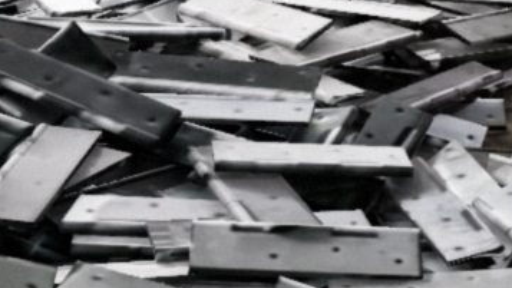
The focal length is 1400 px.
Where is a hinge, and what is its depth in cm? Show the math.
Location: (320, 159)
Edge pixels: (212, 155), (409, 163)
Apparent span = √((409 - 212)² + (163 - 155)²) = 197 px
Real span ≈ 11.8 cm
Distance = focal length · real span / apparent span = 1400 · 11.8 / 197 = 83.9 cm
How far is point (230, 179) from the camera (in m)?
0.80
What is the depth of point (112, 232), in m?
0.77
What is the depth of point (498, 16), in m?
1.06
